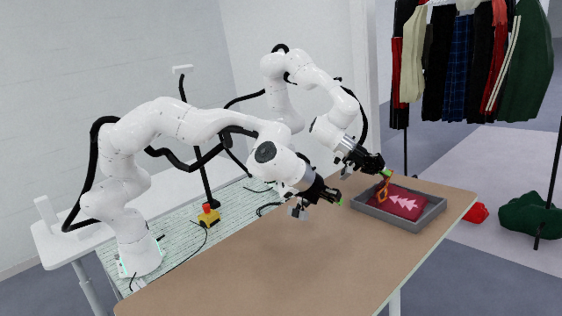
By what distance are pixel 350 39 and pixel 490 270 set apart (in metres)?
1.87

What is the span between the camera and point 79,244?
1.57m

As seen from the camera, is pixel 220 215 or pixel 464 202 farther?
pixel 220 215

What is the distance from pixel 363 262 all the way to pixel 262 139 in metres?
0.48

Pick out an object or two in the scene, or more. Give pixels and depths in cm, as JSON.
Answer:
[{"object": "box", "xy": [435, 211], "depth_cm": 112.2}]

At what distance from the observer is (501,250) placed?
7.167 feet

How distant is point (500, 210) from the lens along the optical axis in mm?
2357

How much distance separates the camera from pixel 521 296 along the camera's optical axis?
1838 mm

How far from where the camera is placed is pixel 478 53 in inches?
80.20

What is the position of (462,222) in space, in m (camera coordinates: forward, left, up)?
(2.522, -1.408, -0.501)

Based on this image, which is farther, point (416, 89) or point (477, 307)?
point (416, 89)

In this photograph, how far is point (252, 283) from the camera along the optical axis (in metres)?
0.97

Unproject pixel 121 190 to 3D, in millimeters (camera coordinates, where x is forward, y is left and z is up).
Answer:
(1137, 558, -115)

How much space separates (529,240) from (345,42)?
1937mm

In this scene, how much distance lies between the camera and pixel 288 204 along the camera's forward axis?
1.38 m

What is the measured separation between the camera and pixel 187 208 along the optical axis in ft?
5.65

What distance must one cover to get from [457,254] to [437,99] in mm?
1085

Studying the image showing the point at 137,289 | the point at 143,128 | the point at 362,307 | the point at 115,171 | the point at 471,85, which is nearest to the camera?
the point at 362,307
